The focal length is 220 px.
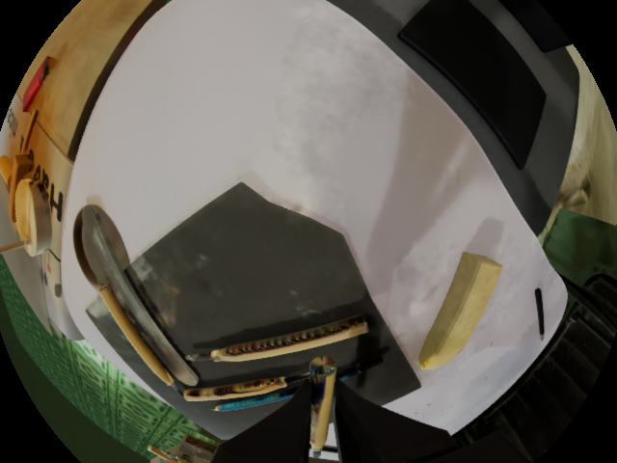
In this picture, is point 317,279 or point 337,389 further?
point 317,279

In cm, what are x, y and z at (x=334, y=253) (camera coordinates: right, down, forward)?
(1.4, 1.2, 12.4)

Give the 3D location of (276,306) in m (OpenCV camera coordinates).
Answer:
(-0.020, 0.047, 0.133)

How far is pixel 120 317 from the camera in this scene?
12.6 cm

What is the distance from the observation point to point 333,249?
12.4cm

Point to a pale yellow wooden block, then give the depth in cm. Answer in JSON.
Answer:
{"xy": [456, 327], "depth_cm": 11.9}

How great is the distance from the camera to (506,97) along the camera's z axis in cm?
14.2

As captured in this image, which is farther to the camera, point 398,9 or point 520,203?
point 520,203

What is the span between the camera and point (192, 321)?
0.450 feet

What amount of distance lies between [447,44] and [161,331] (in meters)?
0.36

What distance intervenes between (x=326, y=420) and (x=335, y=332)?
0.183 feet

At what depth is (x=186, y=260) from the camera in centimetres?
12.4

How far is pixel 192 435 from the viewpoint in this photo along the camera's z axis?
0.22 m

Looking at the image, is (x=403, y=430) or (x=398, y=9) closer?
(x=403, y=430)

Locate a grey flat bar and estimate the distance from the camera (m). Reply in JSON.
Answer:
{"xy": [165, 351], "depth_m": 0.140}

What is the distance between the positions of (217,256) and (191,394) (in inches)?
5.80

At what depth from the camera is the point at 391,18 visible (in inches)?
5.25

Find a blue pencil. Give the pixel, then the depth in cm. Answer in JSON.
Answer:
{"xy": [231, 405], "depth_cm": 15.4}

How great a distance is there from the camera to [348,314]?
0.444ft
